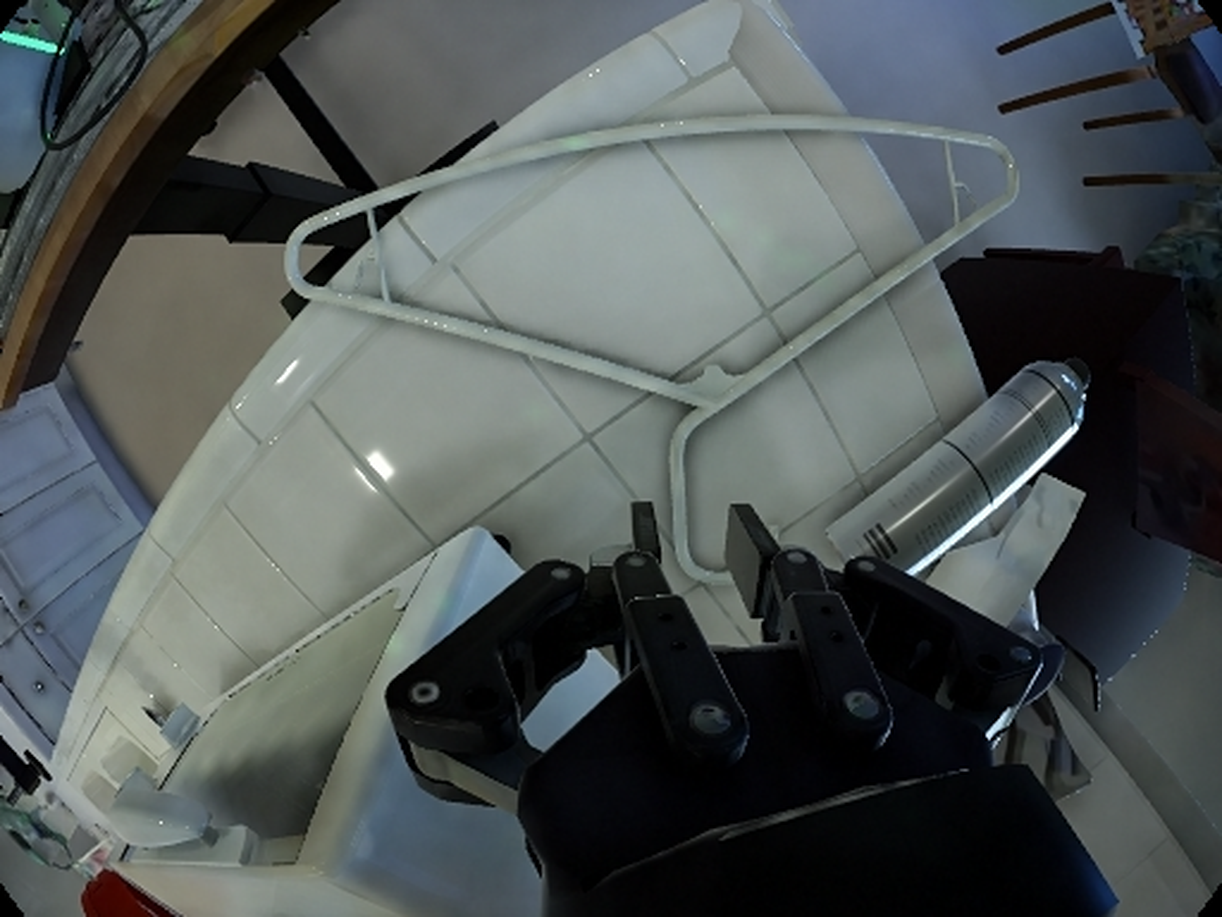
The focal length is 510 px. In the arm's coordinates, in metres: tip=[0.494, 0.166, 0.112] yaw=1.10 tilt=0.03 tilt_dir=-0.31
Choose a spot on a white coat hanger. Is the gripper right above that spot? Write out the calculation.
White coat hanger: pixel (719, 390)
Spot straight below the gripper: (659, 440)
Offset right in the picture ≈ 0.028 m
Offset up in the picture ≈ 0.029 m
Picture right, in the arm's axes = (cos(yaw), sin(yaw)) = (cos(1.10), sin(1.10)) = (0.454, 0.891)
Picture up, in the arm's axes = (-sin(yaw), cos(yaw)) = (-0.891, 0.454)
Move = offset right × picture right + offset up × picture up = 0.028 × (0.454, 0.891) + 0.029 × (-0.891, 0.454) = (-0.013, 0.038) m
Target = tip + move = (0.494, 0.166) + (-0.013, 0.038) = (0.481, 0.204) m
Length of the move = √((-0.013)² + 0.038²) = 0.040 m
Lined up (within 0.02 m)? 0.040 ≥ 0.02, so no
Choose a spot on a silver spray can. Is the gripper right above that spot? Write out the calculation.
Silver spray can: pixel (915, 505)
Spot straight below the gripper: (659, 440)
Offset right in the picture ≈ 0.133 m
Offset up in the picture ≈ -0.018 m
Picture right, in the arm's axes = (cos(yaw), sin(yaw)) = (cos(1.10), sin(1.10)) = (0.454, 0.891)
Picture up, in the arm's axes = (-sin(yaw), cos(yaw)) = (-0.891, 0.454)
Move = offset right × picture right + offset up × picture up = 0.133 × (0.454, 0.891) + (-0.018) × (-0.891, 0.454) = (0.076, 0.110) m
Target = tip + move = (0.494, 0.166) + (0.076, 0.110) = (0.570, 0.276) m
Length of the move = √(0.076² + 0.110²) = 0.134 m
Lined up (within 0.02 m)? 0.134 ≥ 0.02, so no
